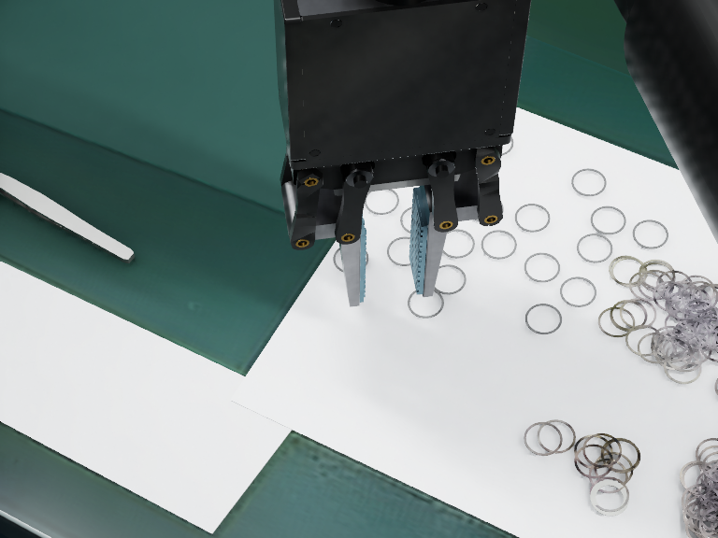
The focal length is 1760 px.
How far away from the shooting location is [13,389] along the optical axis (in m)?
0.842

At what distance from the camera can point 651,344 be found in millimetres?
839

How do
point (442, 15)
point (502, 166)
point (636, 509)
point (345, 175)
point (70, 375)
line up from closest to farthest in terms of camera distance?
point (442, 15) → point (345, 175) → point (636, 509) → point (70, 375) → point (502, 166)

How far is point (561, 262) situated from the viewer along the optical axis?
0.870 m

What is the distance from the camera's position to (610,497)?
2.610ft

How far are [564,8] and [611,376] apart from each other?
0.785 ft

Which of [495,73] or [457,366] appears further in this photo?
[457,366]

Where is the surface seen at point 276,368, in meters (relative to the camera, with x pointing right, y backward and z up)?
(-0.040, -0.842, -0.048)

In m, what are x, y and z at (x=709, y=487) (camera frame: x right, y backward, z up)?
(0.158, -0.792, -0.098)

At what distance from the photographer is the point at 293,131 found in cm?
69.7

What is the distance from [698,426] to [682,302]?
6.7 cm

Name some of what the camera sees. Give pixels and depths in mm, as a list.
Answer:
- small ring [615, 483]: 796 mm
- white paper sheet [375, 365]: 840 mm
- tweezers [61, 218]: 894 mm

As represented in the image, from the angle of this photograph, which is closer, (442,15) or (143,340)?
(442,15)

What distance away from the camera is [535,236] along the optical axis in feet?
2.887

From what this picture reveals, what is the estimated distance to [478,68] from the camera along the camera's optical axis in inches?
26.82

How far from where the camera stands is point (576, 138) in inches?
36.01

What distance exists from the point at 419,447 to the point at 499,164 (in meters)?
0.149

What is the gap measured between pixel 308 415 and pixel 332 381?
2.1cm
